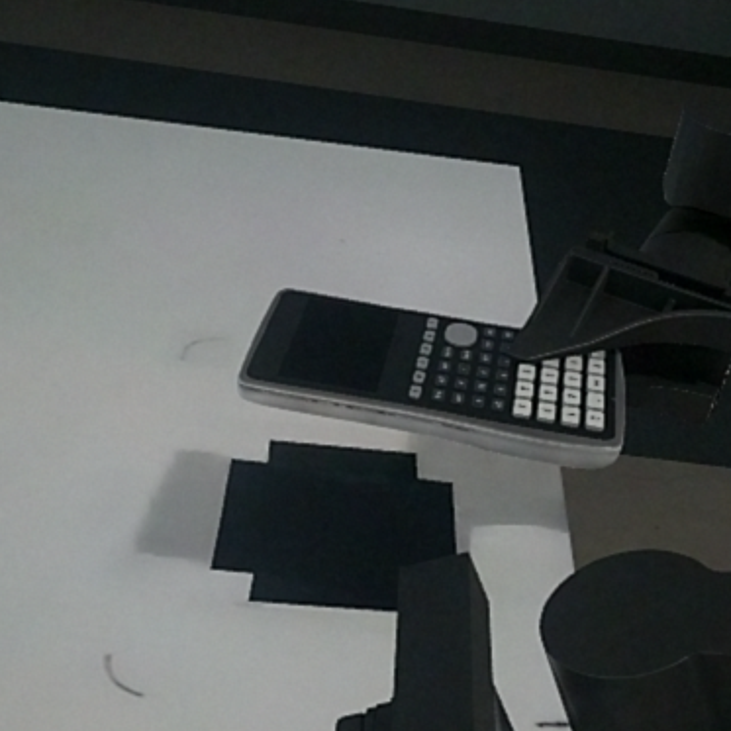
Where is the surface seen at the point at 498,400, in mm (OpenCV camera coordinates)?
(64, 17, 496)

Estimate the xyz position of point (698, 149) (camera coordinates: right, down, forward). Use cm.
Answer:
(18.6, -12.0, 58.4)

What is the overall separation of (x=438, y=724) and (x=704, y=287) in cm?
34.6

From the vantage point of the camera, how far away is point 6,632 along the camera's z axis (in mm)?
583

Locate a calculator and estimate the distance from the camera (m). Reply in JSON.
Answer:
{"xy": [494, 402], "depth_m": 0.495}

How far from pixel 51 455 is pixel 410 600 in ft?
1.39

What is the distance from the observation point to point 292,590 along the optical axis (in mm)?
622

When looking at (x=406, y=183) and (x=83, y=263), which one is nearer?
(x=83, y=263)

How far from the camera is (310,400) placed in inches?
19.54

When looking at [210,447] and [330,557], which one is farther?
[210,447]

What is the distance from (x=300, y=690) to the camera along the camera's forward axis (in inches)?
22.26

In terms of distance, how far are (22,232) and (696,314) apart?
0.60 m

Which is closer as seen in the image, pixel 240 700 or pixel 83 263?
pixel 240 700

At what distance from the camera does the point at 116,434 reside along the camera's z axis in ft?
2.37

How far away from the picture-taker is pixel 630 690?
287mm

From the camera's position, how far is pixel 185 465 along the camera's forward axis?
70.3 centimetres

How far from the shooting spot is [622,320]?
0.55 m

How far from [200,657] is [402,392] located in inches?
7.93
